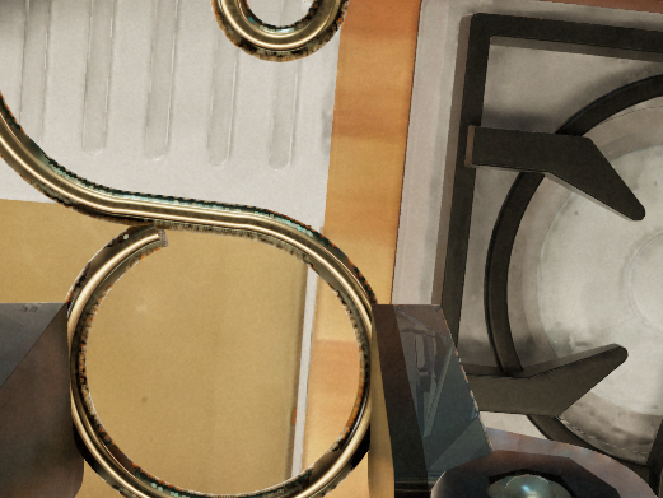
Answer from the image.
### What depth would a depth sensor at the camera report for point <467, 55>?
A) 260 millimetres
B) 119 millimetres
A

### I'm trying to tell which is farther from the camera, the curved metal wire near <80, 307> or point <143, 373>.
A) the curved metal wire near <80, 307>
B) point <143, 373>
B

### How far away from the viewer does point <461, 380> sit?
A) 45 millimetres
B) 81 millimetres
B

